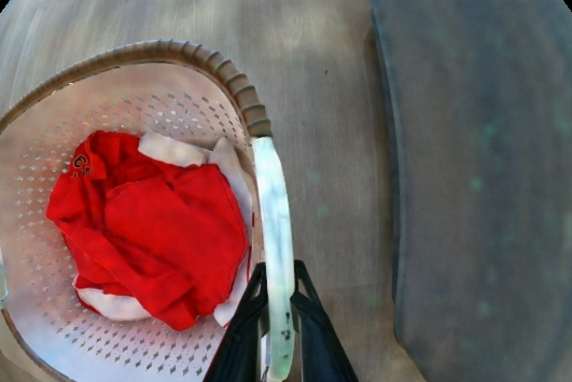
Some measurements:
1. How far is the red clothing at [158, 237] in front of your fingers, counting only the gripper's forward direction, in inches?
3.4 inches
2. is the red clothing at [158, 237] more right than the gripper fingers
no
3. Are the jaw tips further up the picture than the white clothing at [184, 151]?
no
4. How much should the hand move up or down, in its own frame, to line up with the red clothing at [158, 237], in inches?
1.8 inches down
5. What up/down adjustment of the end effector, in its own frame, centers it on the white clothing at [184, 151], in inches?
0.8 inches up
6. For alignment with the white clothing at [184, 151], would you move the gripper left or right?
left
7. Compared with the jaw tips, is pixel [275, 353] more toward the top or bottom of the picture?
bottom
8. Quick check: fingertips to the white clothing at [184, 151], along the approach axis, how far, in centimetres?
11.8 centimetres
